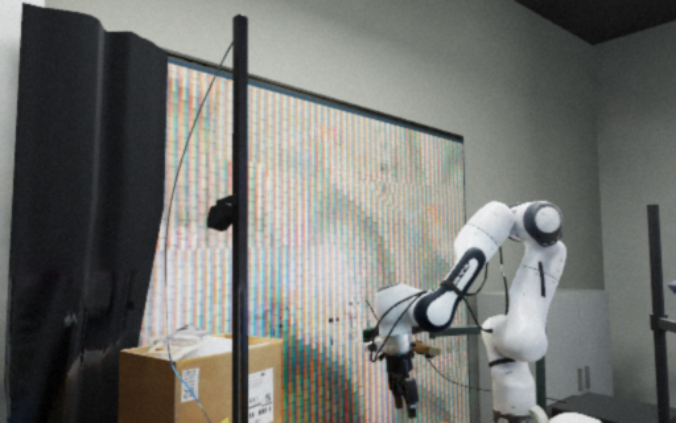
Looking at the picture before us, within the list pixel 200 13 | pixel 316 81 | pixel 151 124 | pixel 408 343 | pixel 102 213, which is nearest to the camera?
pixel 408 343

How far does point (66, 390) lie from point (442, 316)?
105.6 cm

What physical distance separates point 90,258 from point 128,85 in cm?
55.0

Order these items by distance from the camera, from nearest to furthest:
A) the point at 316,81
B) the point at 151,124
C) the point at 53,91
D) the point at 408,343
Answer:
the point at 408,343 < the point at 53,91 < the point at 151,124 < the point at 316,81

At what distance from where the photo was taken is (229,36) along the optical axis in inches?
95.35

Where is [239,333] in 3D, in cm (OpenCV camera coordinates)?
(-18.6, 23.1, 99.4)

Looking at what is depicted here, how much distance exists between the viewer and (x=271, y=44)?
2.572 m

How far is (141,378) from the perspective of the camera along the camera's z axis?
1398 mm

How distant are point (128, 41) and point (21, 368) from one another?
1009mm

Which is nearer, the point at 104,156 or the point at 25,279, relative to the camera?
the point at 25,279

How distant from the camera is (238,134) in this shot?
1028mm

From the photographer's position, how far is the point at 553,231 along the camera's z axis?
1392 mm

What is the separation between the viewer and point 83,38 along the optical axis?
154.3 centimetres

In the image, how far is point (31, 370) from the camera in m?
1.417

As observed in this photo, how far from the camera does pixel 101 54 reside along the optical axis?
161.7 cm

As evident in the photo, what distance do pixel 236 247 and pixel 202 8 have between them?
170.2cm

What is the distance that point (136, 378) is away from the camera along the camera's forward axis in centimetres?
141.3

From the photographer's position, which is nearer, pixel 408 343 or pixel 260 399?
pixel 408 343

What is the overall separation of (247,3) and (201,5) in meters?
0.250

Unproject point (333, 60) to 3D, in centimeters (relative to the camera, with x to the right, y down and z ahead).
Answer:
(-2.5, -81.4, 282.8)

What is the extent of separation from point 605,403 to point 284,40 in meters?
2.131

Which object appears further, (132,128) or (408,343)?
(132,128)

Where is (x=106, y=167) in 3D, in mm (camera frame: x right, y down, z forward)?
(-721, -138, 1634)
